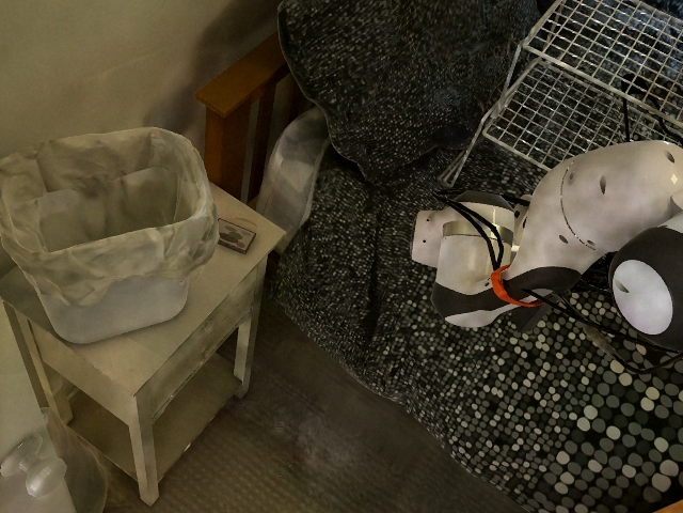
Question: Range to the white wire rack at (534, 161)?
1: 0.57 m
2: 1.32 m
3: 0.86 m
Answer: 2: 1.32 m

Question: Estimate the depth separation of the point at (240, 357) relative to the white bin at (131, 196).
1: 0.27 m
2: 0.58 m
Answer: 2: 0.58 m

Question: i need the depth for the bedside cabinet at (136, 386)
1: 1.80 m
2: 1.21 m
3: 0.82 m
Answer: 2: 1.21 m

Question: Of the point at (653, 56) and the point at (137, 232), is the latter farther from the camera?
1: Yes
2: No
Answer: 2: No

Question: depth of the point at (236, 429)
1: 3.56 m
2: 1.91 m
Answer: 2: 1.91 m

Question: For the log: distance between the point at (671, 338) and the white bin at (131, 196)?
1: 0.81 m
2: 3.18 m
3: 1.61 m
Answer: 1: 0.81 m

